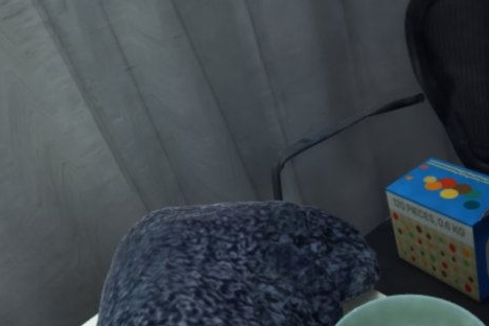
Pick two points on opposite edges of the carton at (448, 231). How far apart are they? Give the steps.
True size ≈ 25.7 cm
Opposite edges: (439, 279), (462, 167)
Apparent size = √((462 − 439)² + (279 − 167)²) = 114 px
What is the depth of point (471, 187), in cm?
106.8
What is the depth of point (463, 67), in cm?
123.0
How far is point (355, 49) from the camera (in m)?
1.548
